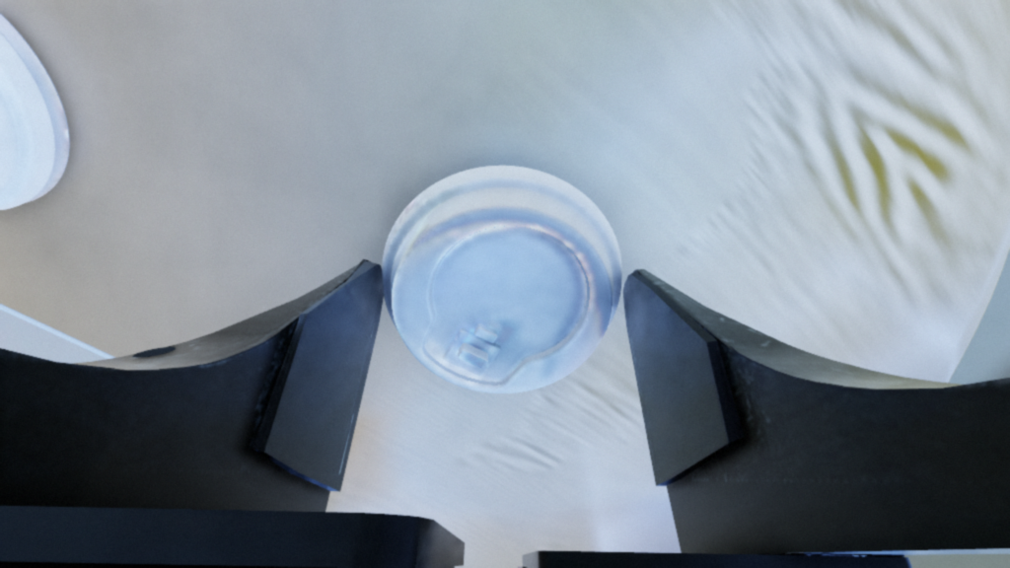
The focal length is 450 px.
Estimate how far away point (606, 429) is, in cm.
22.9
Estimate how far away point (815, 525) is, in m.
0.065
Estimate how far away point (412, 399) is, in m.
0.219
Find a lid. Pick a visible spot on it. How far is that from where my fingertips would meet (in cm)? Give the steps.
Where the fingertips would meet: pixel (502, 262), depth ≈ 14.3 cm
Lid: pixel (468, 259), depth ≈ 13.2 cm
Ahead = object depth - fingertip depth = 13.2 - 14.3 = -1.1 cm
Right of the fingertips ≈ -1.0 cm
Down from the fingertips ≈ 0.0 cm
Distance = √(ahead² + right² + down²) = √((-1.1)² + (-1.0)² + 0.0²) = 1.5 cm
